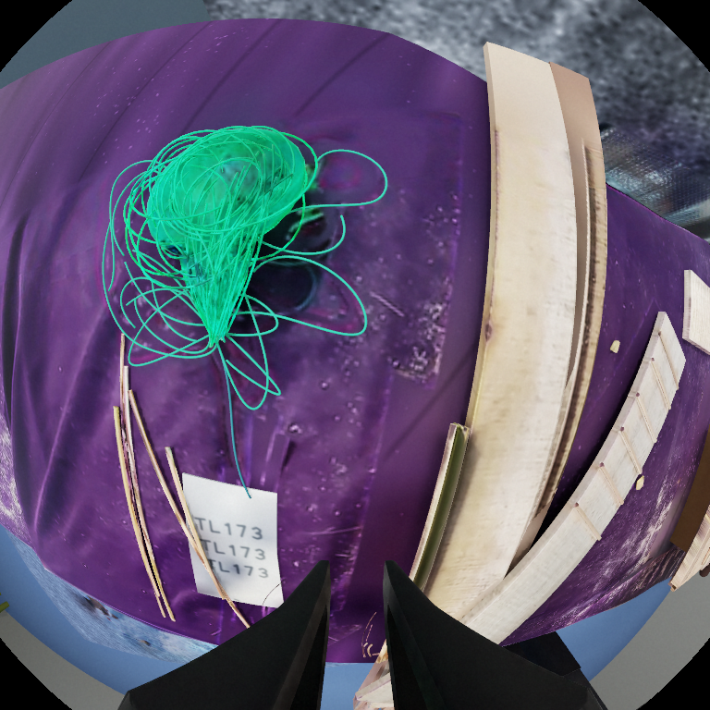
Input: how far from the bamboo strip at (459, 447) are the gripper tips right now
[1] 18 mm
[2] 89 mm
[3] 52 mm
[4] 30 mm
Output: [2]
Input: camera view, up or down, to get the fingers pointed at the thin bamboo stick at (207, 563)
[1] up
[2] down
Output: [2]
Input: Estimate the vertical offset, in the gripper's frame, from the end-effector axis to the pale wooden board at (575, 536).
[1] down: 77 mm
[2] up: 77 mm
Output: [1]
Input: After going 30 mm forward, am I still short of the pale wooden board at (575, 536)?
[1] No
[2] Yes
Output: [2]
